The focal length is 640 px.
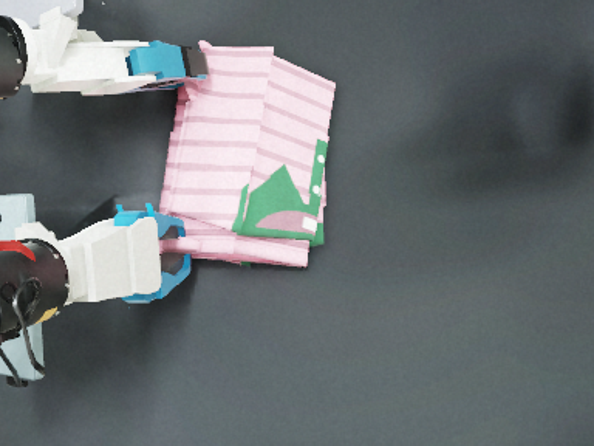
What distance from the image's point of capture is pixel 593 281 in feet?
2.224

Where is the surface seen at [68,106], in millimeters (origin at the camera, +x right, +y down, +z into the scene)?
(-260, -133, 727)

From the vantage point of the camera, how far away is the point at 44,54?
0.530 meters

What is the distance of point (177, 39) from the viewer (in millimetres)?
750

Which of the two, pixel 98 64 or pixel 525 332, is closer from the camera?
pixel 98 64

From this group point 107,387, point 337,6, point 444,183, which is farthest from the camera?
point 337,6

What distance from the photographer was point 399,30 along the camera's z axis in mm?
755

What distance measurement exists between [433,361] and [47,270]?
15.60 inches

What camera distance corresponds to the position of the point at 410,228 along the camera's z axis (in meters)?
0.692

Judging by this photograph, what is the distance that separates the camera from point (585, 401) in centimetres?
64.5

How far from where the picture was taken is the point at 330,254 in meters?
0.683

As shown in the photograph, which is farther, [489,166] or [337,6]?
[337,6]

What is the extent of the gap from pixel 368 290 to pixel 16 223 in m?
0.350

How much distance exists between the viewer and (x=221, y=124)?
0.675m

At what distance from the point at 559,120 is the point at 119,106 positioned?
1.638 ft

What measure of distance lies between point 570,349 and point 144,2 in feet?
2.022

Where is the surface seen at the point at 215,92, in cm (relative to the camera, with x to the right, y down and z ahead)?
(-8.8, -14.1, 69.0)

